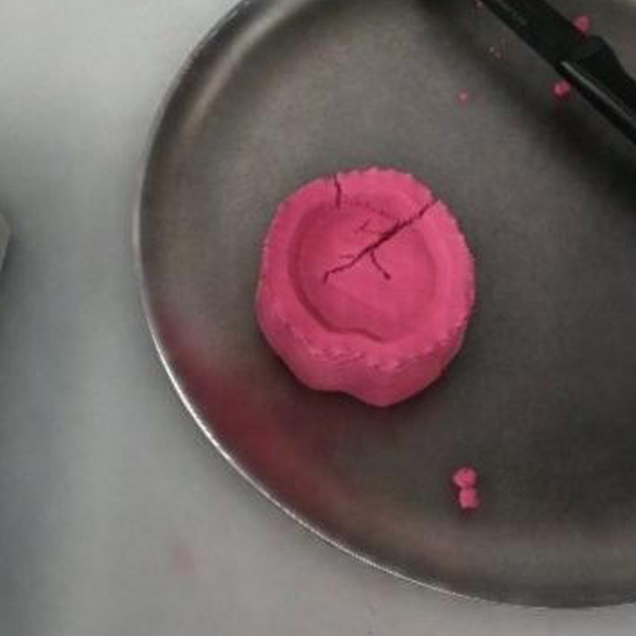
Quick check: width of the pink dough at [369, 369]? Report lengths in centimetres. Leave out the unit.
3.2
Looking at this picture, how long is the pink dough at [369, 369]? Report lengths in centimetres. Leave out the unit.
6.1
Find the distance between the pink dough at [369, 369] and the camera. Report lengths in centimetres. Leave out the unit.
19.9
